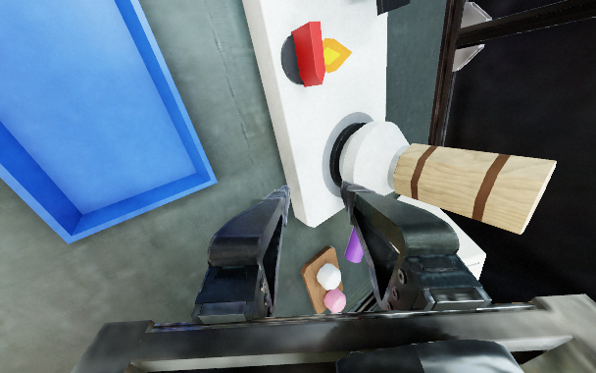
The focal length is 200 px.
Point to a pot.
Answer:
[369, 164]

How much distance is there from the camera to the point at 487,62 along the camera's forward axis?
0.274m

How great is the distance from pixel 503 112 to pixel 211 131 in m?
0.390

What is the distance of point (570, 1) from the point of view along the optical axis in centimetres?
19.5

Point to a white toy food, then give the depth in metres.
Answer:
[328, 281], 0.244 metres

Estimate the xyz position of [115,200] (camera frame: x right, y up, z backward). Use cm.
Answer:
(-11.3, -0.9, -12.3)

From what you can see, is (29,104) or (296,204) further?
(296,204)

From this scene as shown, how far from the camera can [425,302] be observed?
0.196 feet

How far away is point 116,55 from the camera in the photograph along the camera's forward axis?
106 mm

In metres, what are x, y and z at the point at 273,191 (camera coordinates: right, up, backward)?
(-0.015, -0.004, -0.127)

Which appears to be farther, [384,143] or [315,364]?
[384,143]

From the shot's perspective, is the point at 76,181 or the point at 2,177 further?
the point at 76,181

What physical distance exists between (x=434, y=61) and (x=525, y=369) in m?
0.359

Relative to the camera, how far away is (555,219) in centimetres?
28.2

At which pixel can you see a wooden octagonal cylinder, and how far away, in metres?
(500, 198), 0.107 metres

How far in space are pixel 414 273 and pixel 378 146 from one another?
0.380 ft

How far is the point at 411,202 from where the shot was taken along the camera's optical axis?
1.051 feet

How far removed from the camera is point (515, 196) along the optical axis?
103 millimetres

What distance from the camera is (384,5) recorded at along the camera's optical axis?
0.432 feet

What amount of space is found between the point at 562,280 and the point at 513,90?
0.990ft
